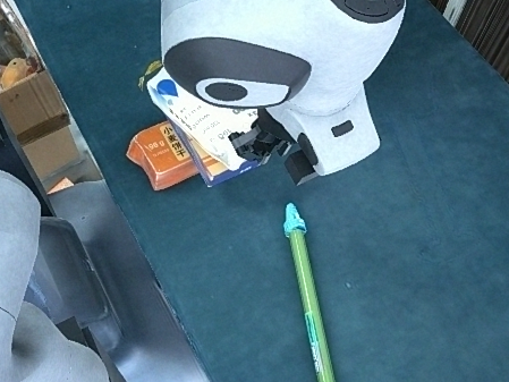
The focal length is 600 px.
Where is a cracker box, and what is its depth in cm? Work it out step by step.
Location: (162, 167)
Edges: (142, 130), (175, 183)
Span in pixels = √((175 - 142)² + (183 - 130)²) = 62 px
Physical span ≈ 9.7 cm
Distance from the camera = focal length × physical span / span in pixels = 600 × 9.7 / 62 = 93.9 cm
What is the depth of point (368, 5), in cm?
40.7
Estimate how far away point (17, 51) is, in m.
1.706
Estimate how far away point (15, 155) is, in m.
1.034
